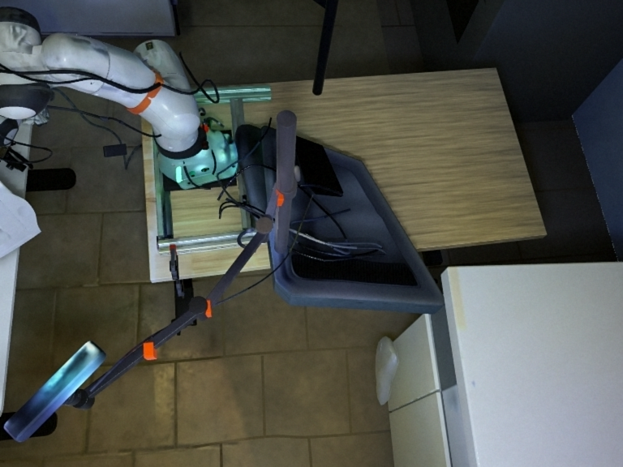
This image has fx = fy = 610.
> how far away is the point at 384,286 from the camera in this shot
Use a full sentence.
Relative to the camera, the point at 384,286 sits at a depth of 159 cm.
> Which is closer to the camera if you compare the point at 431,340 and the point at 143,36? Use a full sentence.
Between the point at 431,340 and the point at 143,36, the one more in the foreground is the point at 431,340.
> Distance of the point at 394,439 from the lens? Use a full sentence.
The point at 394,439 has a depth from the camera of 216 cm.
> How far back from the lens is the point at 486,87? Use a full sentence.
Seen from the camera, the point at 486,87 lies at a depth of 199 cm.
